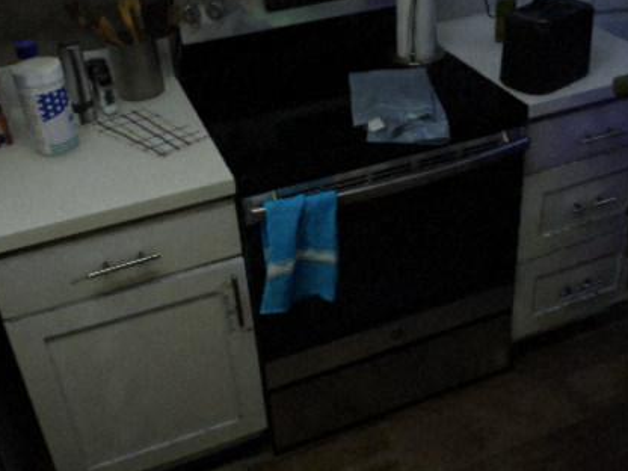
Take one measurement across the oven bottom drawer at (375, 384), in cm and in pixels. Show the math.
Physical size ≈ 74.9 cm
Endpoints: (268, 418), (509, 342)
Size in the image = √((509 - 268)² + (418 - 342)²) = 253 px
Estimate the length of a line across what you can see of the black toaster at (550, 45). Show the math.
Physical size ≈ 23.8 cm
Endpoints: (503, 42), (591, 49)
Size in the image = √((591 - 503)² + (49 - 42)²) = 88 px
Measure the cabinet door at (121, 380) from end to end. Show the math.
Physical size ≈ 52.7 cm
Endpoints: (35, 409), (254, 336)
Size in the image = √((254 - 35)² + (409 - 336)²) = 231 px
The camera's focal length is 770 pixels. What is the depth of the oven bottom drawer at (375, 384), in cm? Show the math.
Distance = focal length · physical size / size in the image = 770 · 74.9 / 253 = 228.0 cm
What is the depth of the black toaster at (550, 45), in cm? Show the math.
Distance = focal length · physical size / size in the image = 770 · 23.8 / 88 = 208.2 cm
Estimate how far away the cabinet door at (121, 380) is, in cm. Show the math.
Distance = focal length · physical size / size in the image = 770 · 52.7 / 231 = 175.7 cm
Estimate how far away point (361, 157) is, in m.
1.786
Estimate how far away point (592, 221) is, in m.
2.233
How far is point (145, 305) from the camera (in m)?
1.756
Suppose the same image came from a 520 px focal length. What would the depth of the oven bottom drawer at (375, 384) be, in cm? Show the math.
Distance = focal length · physical size / size in the image = 520 · 74.9 / 253 = 153.9 cm
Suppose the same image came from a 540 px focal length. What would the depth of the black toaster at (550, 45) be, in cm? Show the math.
Distance = focal length · physical size / size in the image = 540 · 23.8 / 88 = 146.0 cm
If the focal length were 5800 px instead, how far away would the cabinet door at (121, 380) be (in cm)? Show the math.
Distance = focal length · physical size / size in the image = 5800 · 52.7 / 231 = 1323.2 cm
